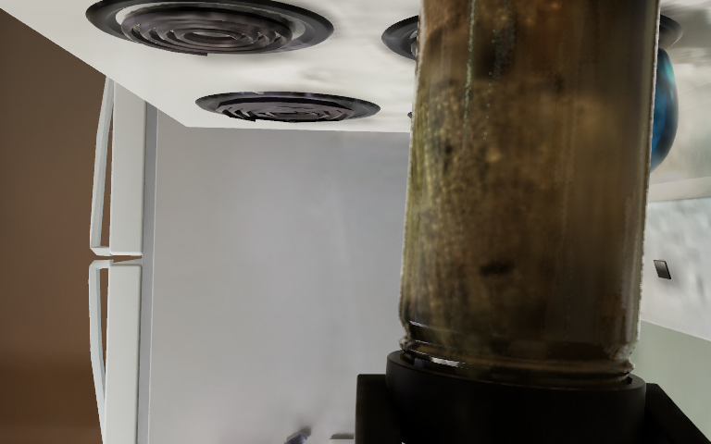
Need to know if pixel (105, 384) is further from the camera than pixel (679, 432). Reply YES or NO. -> YES
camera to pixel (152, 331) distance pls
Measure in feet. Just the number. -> 4.3
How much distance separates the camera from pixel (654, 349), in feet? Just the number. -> 4.1
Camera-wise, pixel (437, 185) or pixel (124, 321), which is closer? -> pixel (437, 185)
